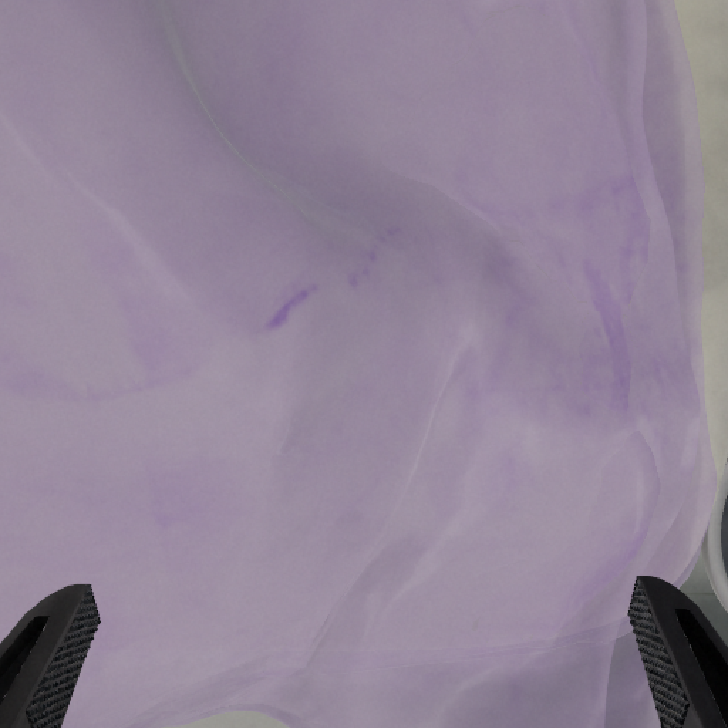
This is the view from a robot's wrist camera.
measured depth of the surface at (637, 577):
5.1 inches
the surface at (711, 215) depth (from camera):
9.0 inches
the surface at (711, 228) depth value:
9.0 inches
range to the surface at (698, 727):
4.1 inches
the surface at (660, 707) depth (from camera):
4.7 inches
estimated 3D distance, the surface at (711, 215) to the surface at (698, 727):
6.6 inches
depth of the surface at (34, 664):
4.6 inches
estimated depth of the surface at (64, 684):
4.9 inches
